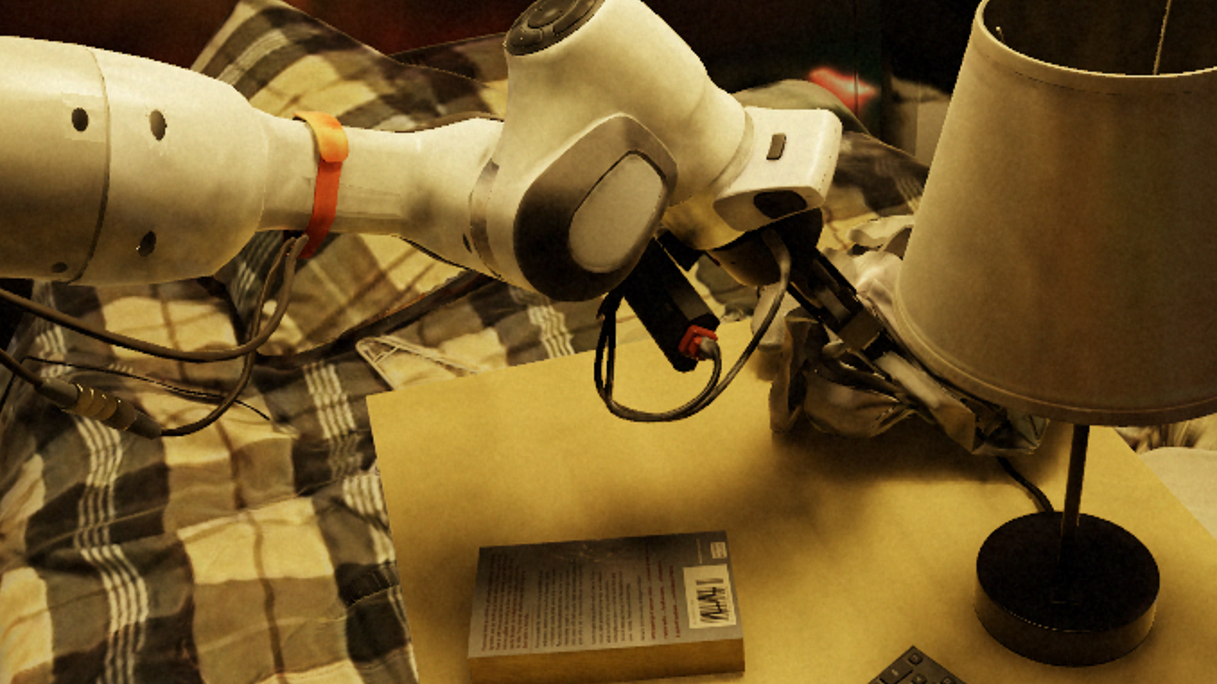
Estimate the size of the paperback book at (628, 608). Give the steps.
Real size ~ 17.0 cm
Endpoints: (470, 620), (737, 600)
Size in pixels = sqrt((737 - 470)**2 + (620 - 600)**2) = 268 px
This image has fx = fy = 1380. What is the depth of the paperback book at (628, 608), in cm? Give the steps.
Depth = focal length * real size / size in pixels = 1380 * 17.0 / 268 = 87.5 cm
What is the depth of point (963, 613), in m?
0.922
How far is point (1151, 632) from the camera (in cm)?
90.5
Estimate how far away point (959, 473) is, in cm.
104.5
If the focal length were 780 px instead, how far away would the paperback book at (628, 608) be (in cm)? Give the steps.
Depth = focal length * real size / size in pixels = 780 * 17.0 / 268 = 49.5 cm
